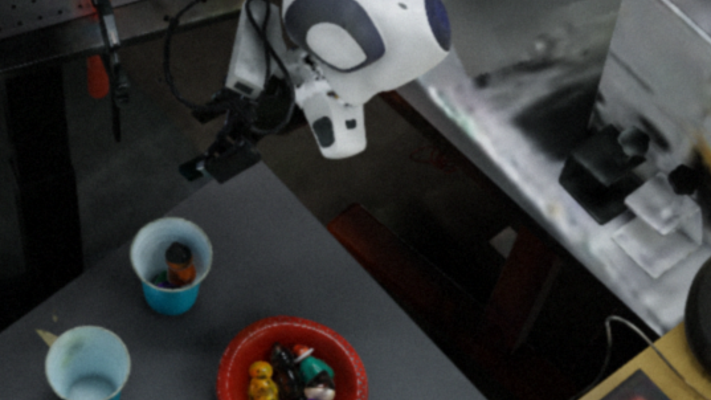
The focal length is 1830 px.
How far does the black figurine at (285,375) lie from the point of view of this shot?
~2.20 m
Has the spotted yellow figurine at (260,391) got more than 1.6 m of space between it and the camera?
yes
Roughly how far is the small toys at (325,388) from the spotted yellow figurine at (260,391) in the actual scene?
~0.08 m
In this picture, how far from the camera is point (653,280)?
~2.44 m
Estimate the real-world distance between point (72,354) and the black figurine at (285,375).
~0.25 m
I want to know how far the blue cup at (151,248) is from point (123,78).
~0.21 m
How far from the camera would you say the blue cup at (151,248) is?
~2.22 m
